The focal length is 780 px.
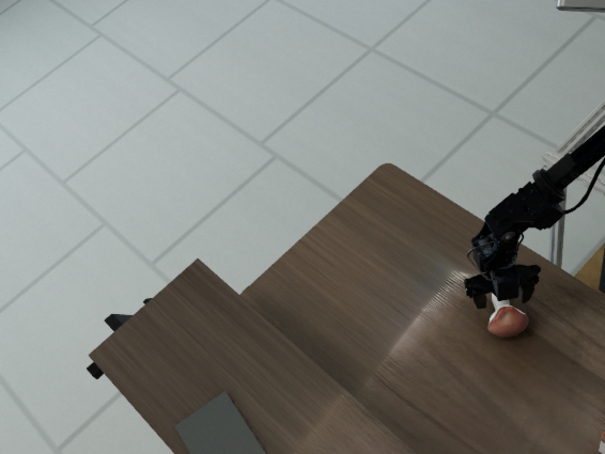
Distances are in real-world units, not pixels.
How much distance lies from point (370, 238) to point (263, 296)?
0.193m

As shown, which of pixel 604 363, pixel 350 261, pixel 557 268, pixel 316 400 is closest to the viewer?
pixel 316 400

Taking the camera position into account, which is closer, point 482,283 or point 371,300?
point 482,283

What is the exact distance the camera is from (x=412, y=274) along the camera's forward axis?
119.2cm

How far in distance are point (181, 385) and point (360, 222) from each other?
16.41 inches

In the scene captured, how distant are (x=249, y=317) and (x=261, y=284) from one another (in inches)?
7.85

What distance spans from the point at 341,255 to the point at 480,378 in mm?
300

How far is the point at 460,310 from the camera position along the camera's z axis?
113.7 centimetres

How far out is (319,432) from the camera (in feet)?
3.056

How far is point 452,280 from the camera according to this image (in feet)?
3.835

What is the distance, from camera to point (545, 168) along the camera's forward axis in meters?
1.290

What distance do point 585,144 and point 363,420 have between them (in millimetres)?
413

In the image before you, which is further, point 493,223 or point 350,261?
point 350,261

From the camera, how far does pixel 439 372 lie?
1089 mm

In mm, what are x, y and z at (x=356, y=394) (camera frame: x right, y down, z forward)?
(76, 236, 1098)

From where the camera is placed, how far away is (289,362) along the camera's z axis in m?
0.995

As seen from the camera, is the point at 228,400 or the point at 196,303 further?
the point at 196,303

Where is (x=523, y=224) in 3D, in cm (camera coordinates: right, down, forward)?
(26.8, -0.3, 94.4)

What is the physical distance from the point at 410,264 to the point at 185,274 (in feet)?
1.128

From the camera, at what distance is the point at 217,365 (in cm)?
101.7

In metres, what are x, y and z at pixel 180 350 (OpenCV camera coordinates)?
(-0.162, 0.164, 1.043)

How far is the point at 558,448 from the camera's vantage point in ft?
3.250

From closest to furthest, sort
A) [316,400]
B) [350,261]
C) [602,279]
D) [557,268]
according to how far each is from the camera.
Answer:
[316,400]
[557,268]
[350,261]
[602,279]
